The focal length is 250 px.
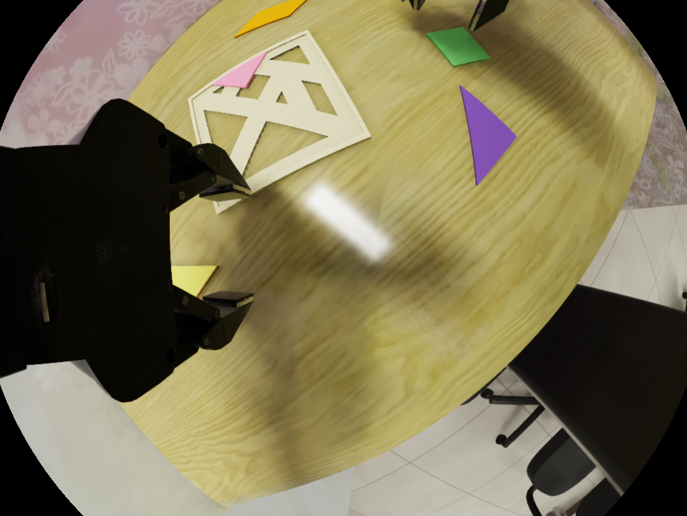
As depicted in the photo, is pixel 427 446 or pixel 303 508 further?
pixel 427 446

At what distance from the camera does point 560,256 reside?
15.2 cm

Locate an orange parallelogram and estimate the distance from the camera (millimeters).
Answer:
(292, 6), 161 millimeters

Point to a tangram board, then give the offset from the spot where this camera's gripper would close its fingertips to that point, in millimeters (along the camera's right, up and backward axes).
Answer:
(283,77), offset (21, 141, -9)

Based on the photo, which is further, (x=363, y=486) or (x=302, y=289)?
(x=363, y=486)

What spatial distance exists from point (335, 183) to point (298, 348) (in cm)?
12.5

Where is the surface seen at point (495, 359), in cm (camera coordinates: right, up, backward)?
(12.1, -8.1, -16.4)

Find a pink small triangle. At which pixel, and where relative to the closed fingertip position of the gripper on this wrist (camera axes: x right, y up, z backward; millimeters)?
(237, 79), offset (-22, 149, -12)

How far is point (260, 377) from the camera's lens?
0.19 m

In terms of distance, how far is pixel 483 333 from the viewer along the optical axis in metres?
0.16

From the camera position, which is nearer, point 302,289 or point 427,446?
point 302,289

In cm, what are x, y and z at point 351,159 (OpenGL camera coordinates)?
(0.5, 6.9, -16.9)

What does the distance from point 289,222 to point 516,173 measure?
177mm

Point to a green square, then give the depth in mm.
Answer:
(455, 38), 147 mm

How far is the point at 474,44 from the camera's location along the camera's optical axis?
14.5 centimetres

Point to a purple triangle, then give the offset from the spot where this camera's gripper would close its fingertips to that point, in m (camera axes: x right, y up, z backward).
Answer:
[494,140], offset (0.184, 0.080, 0.007)

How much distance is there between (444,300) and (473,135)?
124mm

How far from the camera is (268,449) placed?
0.20 m

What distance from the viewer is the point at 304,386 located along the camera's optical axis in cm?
18.4

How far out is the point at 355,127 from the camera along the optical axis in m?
0.16

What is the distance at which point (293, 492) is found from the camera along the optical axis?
342mm

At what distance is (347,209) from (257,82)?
0.464 feet
